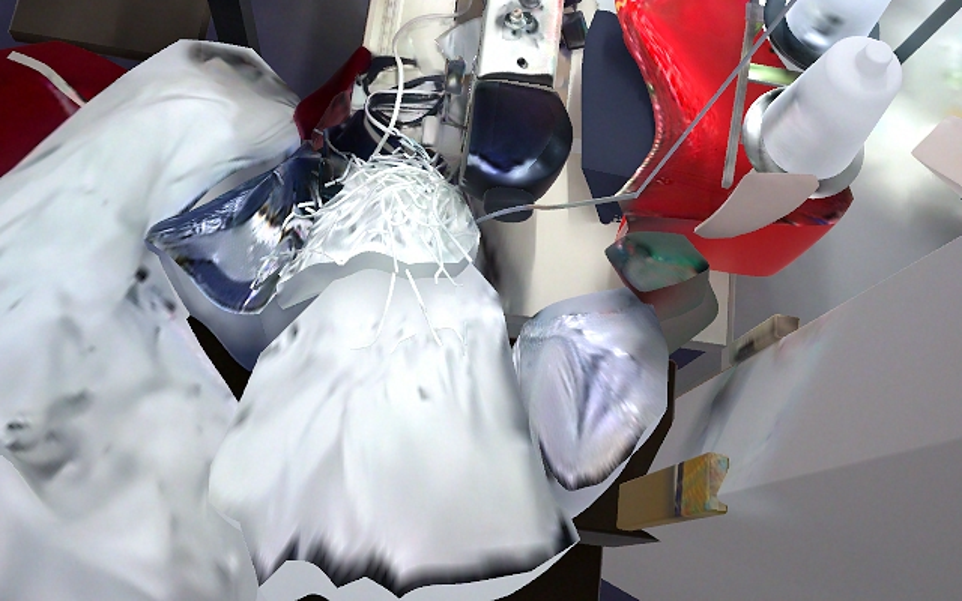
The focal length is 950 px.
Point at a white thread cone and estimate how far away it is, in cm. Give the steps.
Location: (830, 113)
Edges: (778, 165), (892, 51)
Span in pixels = √((892 − 778)² + (165 − 51)²) = 161 px
Physical span ≈ 16.6 cm
Distance = focal length × physical span ÷ span in pixels = 950 × 16.6 ÷ 161 = 98.0 cm
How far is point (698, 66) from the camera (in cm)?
119.3
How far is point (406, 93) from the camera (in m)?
1.329
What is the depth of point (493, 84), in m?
1.119
